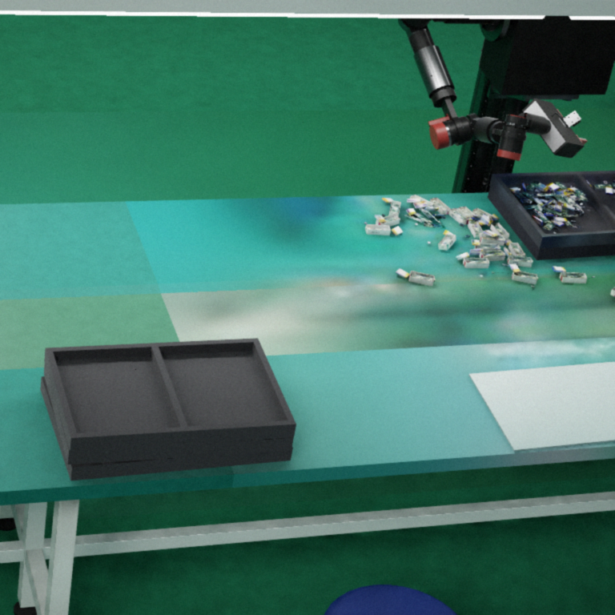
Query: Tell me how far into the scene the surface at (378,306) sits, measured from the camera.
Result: 406 cm from the camera.
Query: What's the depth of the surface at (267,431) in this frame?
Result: The depth is 347 cm.
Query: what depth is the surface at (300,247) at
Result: About 421 cm from the camera.
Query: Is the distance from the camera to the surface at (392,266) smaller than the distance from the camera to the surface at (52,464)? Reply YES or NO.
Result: NO
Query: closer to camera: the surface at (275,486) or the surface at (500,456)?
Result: It's the surface at (500,456).
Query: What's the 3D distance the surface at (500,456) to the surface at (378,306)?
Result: Estimated: 55 cm.
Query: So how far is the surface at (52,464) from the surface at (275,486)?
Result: It's about 116 cm.
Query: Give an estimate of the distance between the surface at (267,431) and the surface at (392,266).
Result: Best guess: 85 cm.
